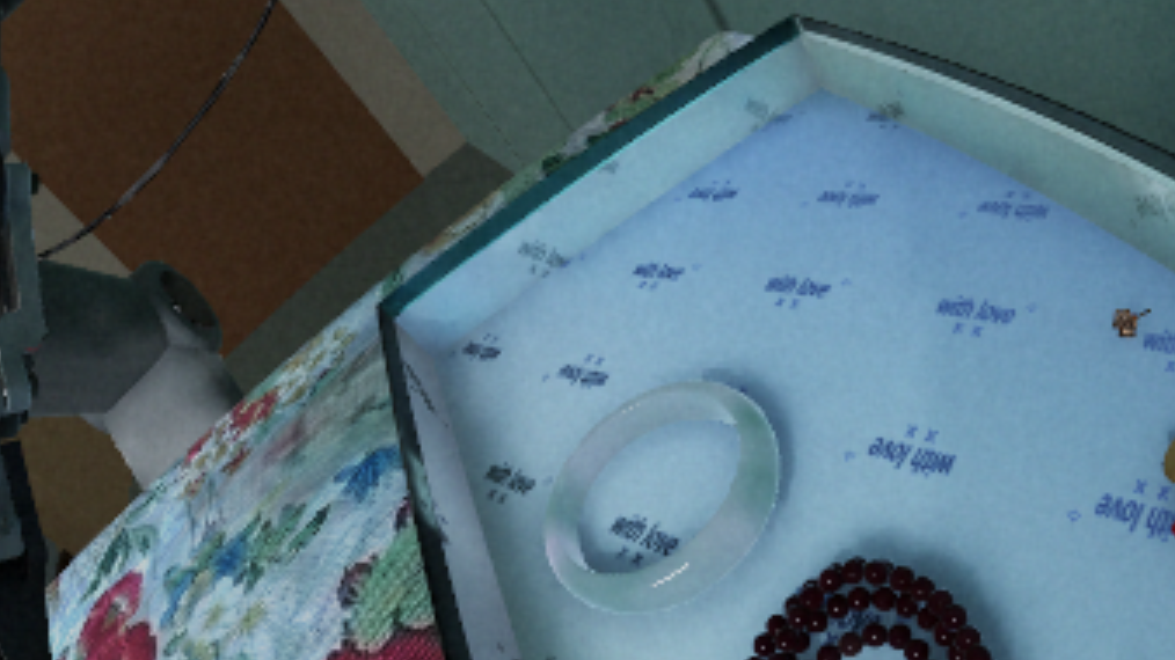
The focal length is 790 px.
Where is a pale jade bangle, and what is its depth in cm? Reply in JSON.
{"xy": [724, 550], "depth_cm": 18.1}
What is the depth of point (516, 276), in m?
0.321
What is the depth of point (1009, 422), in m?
0.173
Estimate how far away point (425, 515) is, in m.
0.217
